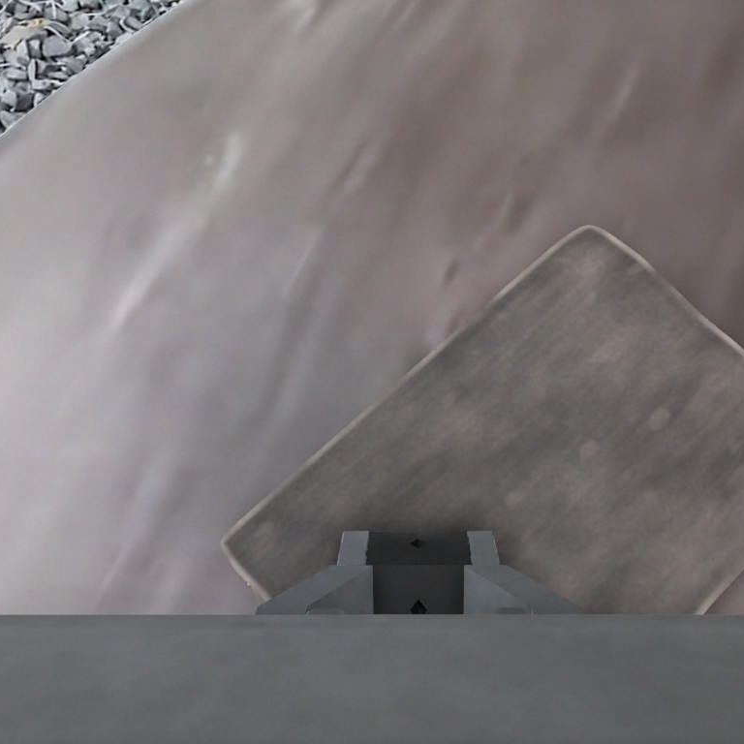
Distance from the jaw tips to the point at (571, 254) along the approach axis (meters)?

0.040 m

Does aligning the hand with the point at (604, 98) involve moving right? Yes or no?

yes

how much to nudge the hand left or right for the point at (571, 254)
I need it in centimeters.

right 3.5 cm

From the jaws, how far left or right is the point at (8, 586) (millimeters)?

left 86 mm

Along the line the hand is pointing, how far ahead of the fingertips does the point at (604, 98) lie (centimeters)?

6.5 cm

